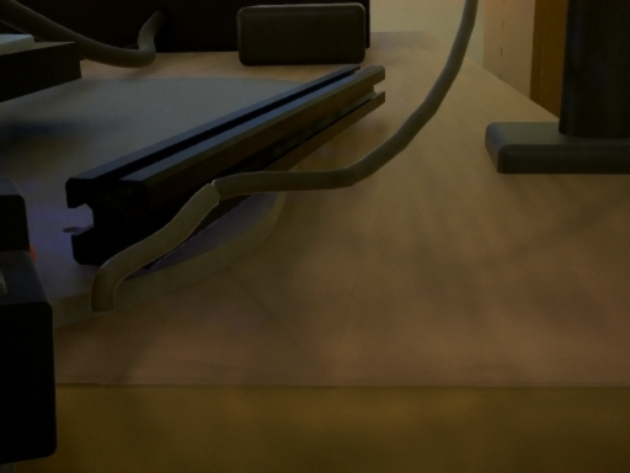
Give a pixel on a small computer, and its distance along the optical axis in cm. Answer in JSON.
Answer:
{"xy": [305, 25], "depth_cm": 71.8}

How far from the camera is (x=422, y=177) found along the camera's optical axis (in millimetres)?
287

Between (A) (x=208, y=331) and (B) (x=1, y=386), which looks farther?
(A) (x=208, y=331)

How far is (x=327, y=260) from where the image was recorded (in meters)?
0.20

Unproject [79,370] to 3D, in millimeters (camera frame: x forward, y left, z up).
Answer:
(146, 42, -24)

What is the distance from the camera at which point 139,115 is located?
0.41 m

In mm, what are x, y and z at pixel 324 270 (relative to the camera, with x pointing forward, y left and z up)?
(194, -2, -8)

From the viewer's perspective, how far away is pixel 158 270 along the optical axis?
17.8 cm

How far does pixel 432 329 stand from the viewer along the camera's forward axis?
6.26 inches

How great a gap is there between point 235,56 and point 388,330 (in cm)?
75.0

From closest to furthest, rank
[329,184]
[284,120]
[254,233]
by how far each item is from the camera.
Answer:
[329,184], [254,233], [284,120]

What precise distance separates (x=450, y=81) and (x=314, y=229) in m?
0.06

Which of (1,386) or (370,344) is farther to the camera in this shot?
(370,344)

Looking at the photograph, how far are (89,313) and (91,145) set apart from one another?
17.5cm

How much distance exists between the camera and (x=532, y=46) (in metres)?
1.53

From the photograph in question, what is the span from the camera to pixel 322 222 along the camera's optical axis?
0.23 m

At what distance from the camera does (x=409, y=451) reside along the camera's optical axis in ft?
0.46

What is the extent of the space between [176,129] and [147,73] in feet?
1.19
